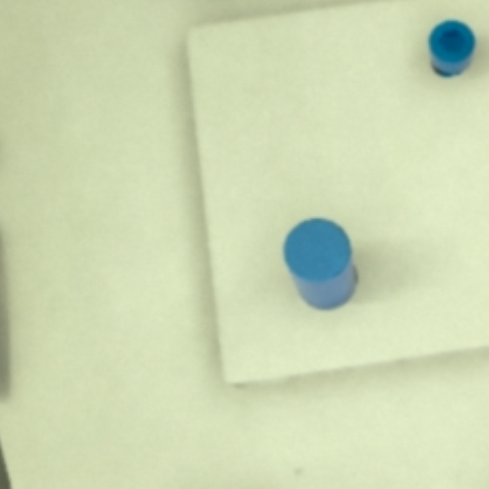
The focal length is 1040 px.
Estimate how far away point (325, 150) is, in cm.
29.5
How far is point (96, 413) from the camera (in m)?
0.291
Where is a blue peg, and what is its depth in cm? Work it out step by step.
Location: (325, 242)
Endpoints: (291, 274), (351, 254)
Span in pixels = sqrt((351 - 291)^2 + (274 - 254)^2) = 63 px
Real span ≈ 1.5 cm
Distance from the camera = focal length * real span / span in pixels = 1040 * 1.5 / 63 = 24.8 cm
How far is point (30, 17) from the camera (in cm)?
31.9
